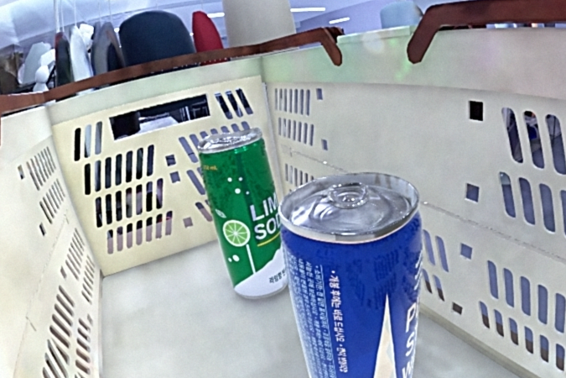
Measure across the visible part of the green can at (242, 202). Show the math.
Actual size ≈ 13.5 cm
Opposite edges: (227, 132), (264, 298)
Apparent size = √((264 - 227)² + (298 - 132)²) = 170 px
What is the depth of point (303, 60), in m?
0.264
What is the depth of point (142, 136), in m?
0.290
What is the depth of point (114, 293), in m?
0.271
